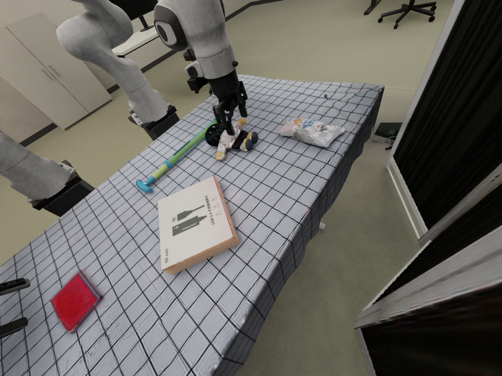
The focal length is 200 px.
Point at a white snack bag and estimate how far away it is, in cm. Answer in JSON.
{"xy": [308, 128], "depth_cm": 59.6}
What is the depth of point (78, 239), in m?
0.589
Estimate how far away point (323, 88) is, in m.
0.768
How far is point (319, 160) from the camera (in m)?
0.550
